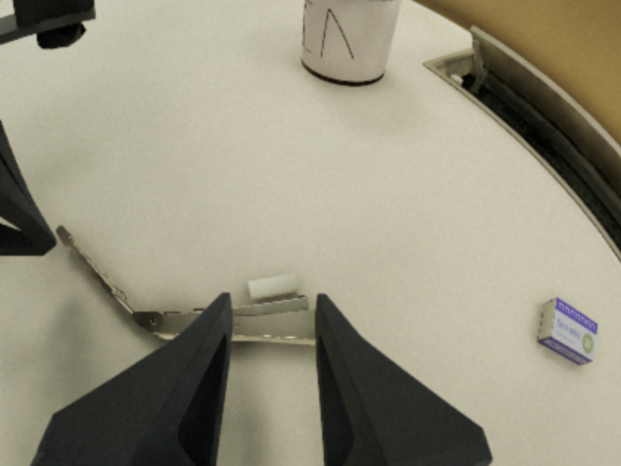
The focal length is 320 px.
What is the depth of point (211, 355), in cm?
8.0
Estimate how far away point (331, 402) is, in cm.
8.4
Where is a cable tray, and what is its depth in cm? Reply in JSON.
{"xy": [496, 47], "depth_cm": 23.9}
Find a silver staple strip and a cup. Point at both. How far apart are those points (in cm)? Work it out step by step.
Silver staple strip: at (271, 288), depth: about 16.2 cm
Cup: at (337, 11), depth: about 20.3 cm
Difference in the image plane: about 20.1 cm
Depth difference = 20.3 - 16.2 = 4.1 cm
Straight-line distance = sqrt(difference in the image plane^2 + depth difference^2) = sqrt(20.1^2 + 4.1^2) = 20.5 cm
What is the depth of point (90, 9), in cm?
6.9
